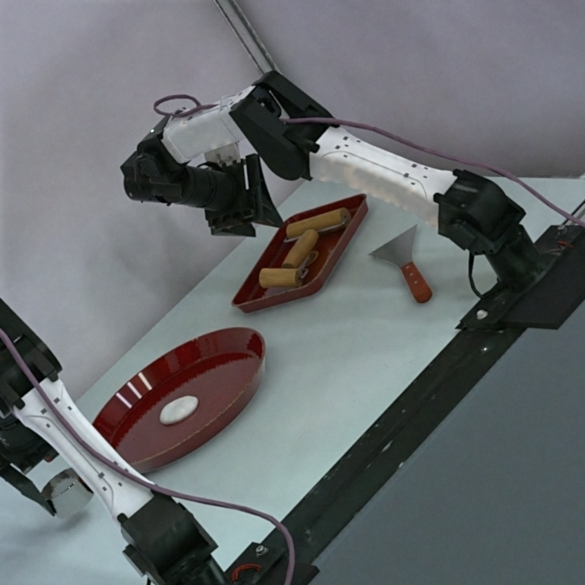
The z-distance from the camera to the white dough at (170, 416) is 3.08 metres.
The range offset of the wooden double ended dough roller at (324, 223) beyond the spot at (551, 285) is 0.55 metres.
The camera sees the red round tray at (127, 415) at a depth of 3.18 metres.
